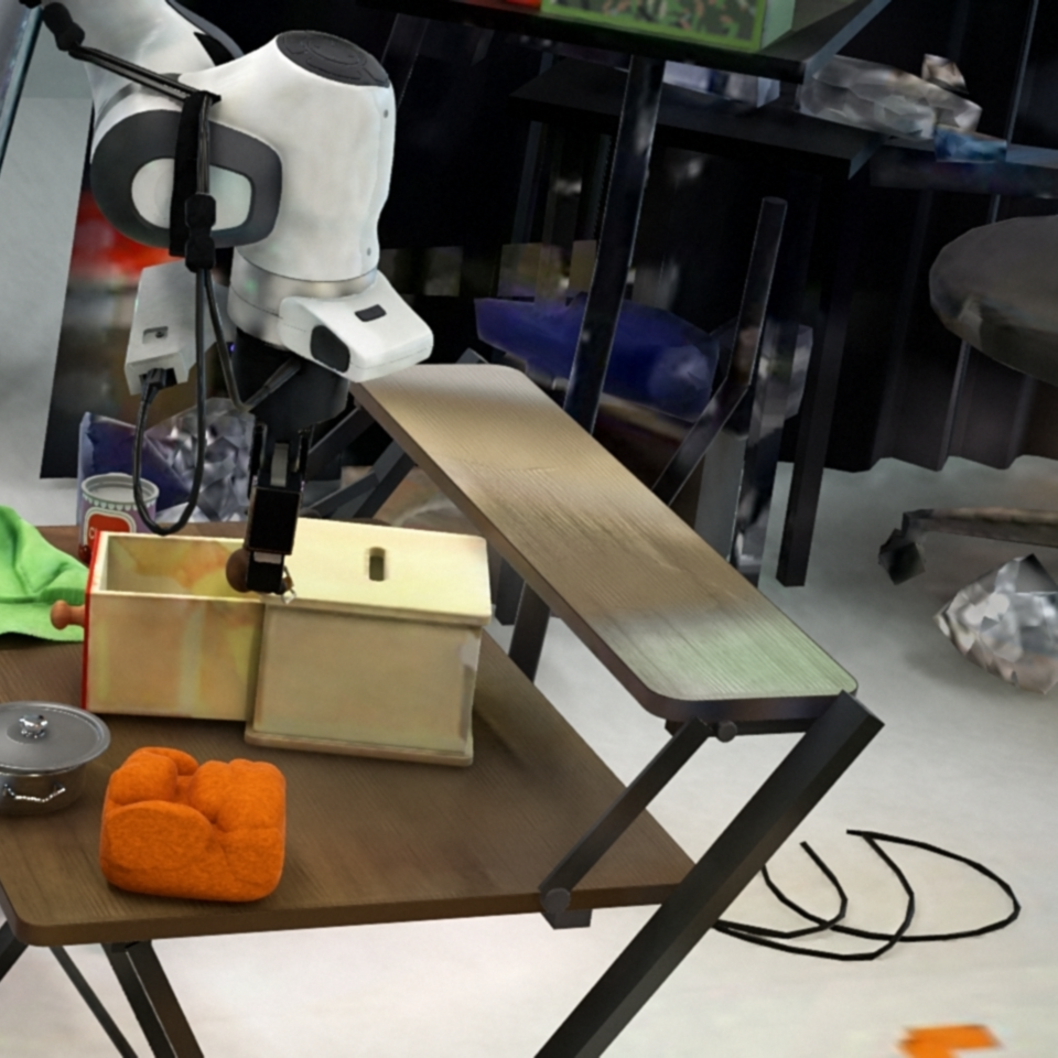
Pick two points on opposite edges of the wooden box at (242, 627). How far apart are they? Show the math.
Actual size ≈ 29.7 cm
Opposite edges: (50, 608), (479, 652)
Size in pixels = √((479 − 50)² + (652 − 608)²) = 431 px
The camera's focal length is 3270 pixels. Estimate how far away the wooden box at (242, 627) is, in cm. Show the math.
Distance from the camera = focal length × actual size / size in pixels = 3270 × 29.7 / 431 = 225.3 cm
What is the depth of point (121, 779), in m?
1.963
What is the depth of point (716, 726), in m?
2.022
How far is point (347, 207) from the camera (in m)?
1.930
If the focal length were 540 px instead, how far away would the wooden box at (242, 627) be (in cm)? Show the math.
Distance from the camera = focal length × actual size / size in pixels = 540 × 29.7 / 431 = 37.2 cm
